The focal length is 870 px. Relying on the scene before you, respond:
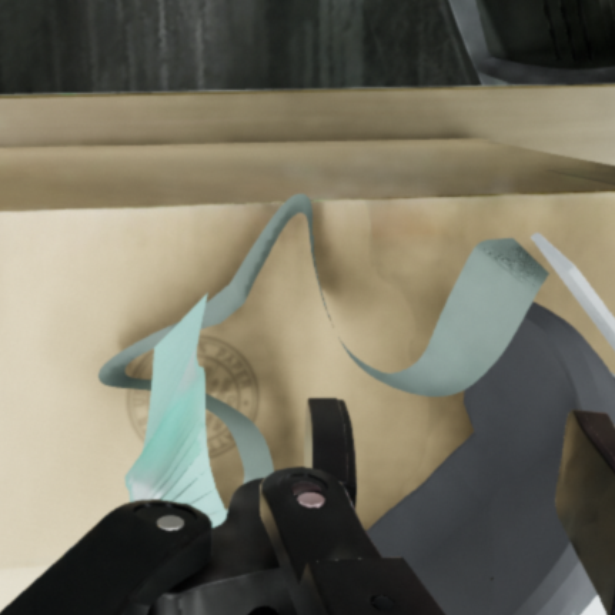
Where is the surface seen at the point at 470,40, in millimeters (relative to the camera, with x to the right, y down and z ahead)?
(154, -253, 823)

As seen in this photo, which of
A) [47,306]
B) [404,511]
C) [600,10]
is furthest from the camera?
[600,10]

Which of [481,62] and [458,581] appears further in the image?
[481,62]

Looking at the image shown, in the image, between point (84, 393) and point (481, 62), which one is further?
point (481, 62)

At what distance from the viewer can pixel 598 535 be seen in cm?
14.3

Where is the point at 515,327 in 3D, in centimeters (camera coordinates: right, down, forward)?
(7.1, 0.7, 29.6)

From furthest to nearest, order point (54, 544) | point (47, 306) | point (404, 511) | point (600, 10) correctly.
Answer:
point (600, 10)
point (404, 511)
point (54, 544)
point (47, 306)

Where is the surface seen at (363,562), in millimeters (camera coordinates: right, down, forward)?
(6, 27, 93)

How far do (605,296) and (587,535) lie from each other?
0.241 m

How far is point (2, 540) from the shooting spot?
0.341 meters

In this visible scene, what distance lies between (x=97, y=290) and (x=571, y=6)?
550 millimetres

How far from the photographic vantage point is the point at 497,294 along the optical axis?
29.6 centimetres

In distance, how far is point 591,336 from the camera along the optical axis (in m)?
0.375

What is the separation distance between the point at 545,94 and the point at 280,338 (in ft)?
1.196

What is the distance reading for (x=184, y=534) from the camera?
112 mm

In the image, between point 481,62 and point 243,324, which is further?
point 481,62

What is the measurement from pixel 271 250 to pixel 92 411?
3.64 inches

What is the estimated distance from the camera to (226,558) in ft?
0.387

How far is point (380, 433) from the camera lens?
365mm

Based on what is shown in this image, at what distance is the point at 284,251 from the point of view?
337 mm

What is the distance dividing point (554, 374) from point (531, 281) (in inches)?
2.33

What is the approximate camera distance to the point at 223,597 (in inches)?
4.49

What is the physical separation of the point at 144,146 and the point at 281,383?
0.265 metres
